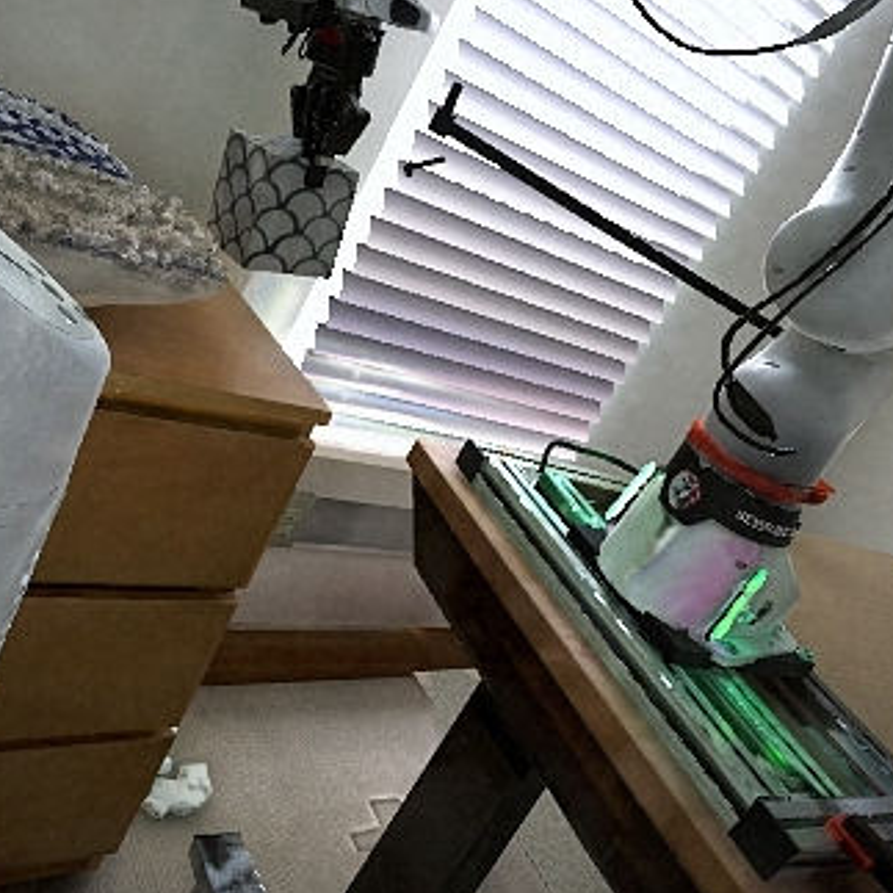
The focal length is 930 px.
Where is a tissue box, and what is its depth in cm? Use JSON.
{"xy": [261, 178], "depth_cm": 97.1}
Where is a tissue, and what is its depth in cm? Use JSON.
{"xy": [189, 783], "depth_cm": 141.4}
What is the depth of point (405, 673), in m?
1.988
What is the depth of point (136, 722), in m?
1.112
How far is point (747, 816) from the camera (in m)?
0.660
